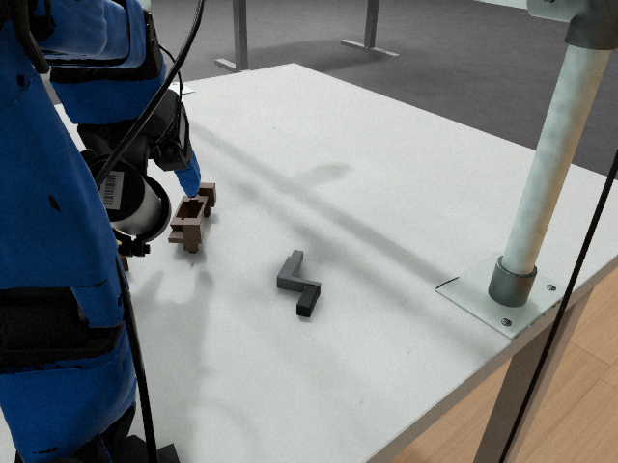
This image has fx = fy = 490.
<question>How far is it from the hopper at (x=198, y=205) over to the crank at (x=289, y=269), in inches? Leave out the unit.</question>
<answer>5.1</answer>
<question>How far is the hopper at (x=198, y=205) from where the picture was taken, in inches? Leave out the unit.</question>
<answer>19.4</answer>
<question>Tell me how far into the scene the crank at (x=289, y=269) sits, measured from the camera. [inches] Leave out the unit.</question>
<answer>16.7</answer>
